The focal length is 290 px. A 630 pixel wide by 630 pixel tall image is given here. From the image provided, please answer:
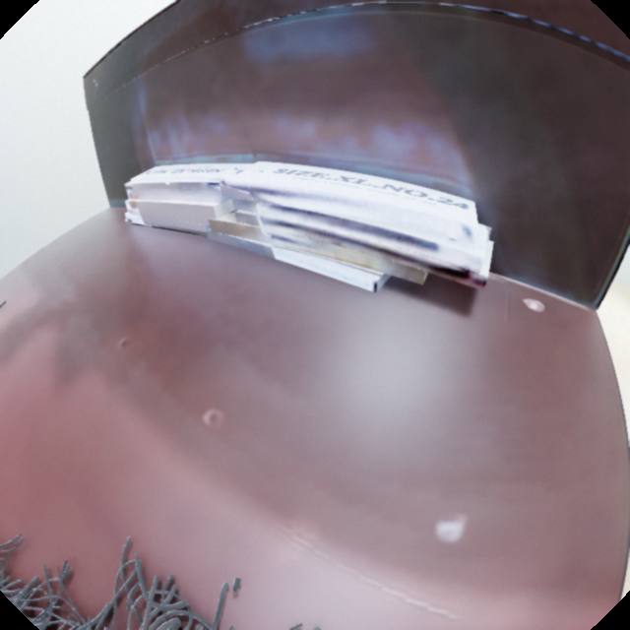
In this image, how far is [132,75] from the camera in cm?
13.9

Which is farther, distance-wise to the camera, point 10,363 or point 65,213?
point 65,213

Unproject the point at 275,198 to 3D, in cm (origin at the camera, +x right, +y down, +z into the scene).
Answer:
(-1.7, -5.0, 11.6)

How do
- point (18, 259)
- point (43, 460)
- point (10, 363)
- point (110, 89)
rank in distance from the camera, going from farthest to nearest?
1. point (18, 259)
2. point (110, 89)
3. point (10, 363)
4. point (43, 460)

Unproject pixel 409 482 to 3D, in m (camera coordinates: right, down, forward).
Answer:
(0.022, 0.038, 0.056)

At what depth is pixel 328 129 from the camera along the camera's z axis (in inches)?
4.59

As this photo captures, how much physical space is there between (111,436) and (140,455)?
0.013 metres

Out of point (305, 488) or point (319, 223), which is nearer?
point (305, 488)

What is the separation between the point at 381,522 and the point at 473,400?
0.140 ft

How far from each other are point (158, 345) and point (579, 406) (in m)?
0.146

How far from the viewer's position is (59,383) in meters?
0.078

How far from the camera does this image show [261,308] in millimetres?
106

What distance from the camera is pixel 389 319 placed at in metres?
0.098

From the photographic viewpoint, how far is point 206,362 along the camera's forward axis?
0.087 meters

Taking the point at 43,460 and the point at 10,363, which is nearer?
the point at 43,460

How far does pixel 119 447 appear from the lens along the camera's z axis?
0.063 m

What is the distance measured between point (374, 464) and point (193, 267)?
0.393 ft

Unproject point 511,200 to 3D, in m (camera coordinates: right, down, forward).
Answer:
(0.082, -0.048, 0.095)

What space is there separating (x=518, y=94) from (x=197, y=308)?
0.154 m

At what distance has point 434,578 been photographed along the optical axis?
0.124 ft

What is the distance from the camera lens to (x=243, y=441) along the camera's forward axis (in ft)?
0.218

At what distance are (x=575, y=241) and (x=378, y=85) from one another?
0.355 feet

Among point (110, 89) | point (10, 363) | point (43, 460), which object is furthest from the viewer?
point (110, 89)
